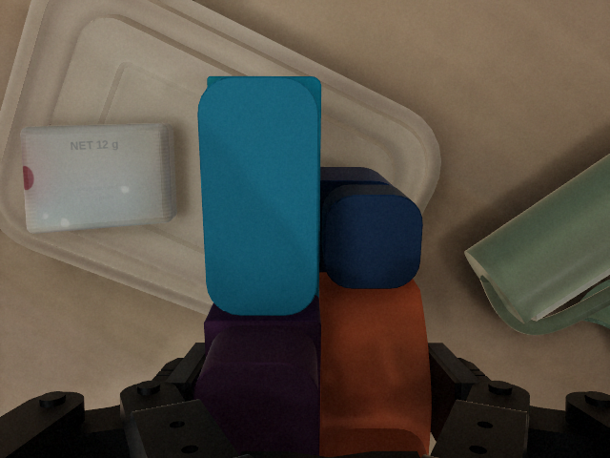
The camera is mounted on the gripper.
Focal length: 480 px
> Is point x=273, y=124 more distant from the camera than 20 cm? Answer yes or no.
No
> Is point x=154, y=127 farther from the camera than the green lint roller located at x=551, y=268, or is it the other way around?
The green lint roller located at x=551, y=268
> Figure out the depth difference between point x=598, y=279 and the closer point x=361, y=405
About 9.4 cm
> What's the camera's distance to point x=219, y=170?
About 11.7 cm
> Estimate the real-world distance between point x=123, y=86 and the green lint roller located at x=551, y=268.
About 20.4 cm
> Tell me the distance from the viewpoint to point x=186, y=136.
About 19.9 cm
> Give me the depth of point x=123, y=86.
About 19.4 cm
